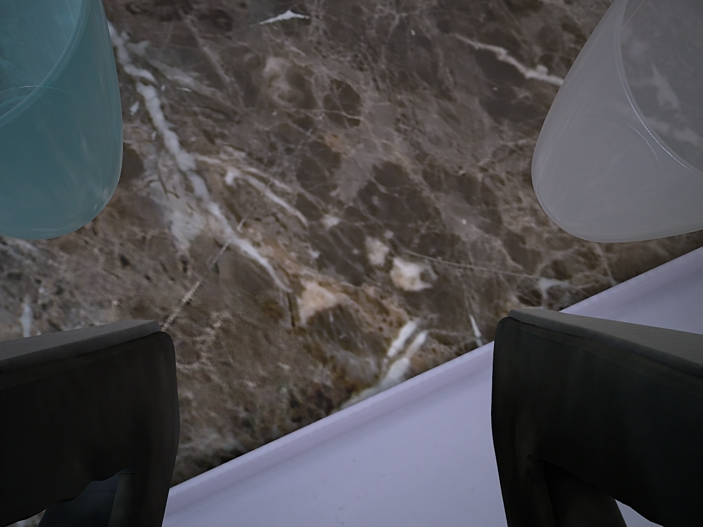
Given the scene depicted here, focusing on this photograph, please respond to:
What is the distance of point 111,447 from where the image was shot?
6.2 cm

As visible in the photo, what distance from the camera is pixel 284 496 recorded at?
0.829ft

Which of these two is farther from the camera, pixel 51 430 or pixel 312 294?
pixel 312 294

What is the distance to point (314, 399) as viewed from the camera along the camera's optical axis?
0.264 metres

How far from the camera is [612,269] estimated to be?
28.8 centimetres

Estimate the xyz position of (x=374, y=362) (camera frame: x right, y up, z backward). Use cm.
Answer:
(0.8, -3.5, -27.0)

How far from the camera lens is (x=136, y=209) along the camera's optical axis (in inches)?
10.66

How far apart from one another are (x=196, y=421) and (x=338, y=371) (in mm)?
51

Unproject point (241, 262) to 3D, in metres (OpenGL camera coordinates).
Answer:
(-0.039, 0.000, -0.271)

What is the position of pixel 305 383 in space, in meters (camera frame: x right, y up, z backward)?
(-0.016, -0.042, -0.265)

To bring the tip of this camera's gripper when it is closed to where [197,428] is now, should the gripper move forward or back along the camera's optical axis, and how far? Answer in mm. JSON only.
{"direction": "forward", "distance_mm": 175}

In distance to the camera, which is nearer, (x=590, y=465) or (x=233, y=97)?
(x=590, y=465)

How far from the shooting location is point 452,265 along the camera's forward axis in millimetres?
281

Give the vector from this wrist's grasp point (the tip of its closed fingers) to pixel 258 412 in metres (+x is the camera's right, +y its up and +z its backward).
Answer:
(-0.029, -0.040, -0.178)

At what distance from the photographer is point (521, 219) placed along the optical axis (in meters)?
0.288

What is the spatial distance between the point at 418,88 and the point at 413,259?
0.068m

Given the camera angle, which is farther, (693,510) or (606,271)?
(606,271)

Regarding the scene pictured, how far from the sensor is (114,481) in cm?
7.1

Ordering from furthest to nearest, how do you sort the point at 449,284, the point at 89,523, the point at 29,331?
the point at 449,284, the point at 29,331, the point at 89,523

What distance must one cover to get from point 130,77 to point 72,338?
0.789ft

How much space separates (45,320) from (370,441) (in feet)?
0.386

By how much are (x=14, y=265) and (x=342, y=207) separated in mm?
116

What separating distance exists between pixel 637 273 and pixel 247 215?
148mm

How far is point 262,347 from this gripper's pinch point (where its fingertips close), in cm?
18.6

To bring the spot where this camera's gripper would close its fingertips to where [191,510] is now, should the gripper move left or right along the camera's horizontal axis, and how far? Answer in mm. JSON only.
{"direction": "left", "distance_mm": 50}

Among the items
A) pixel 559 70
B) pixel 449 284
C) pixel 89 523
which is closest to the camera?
pixel 89 523

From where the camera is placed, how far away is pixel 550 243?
0.942 ft
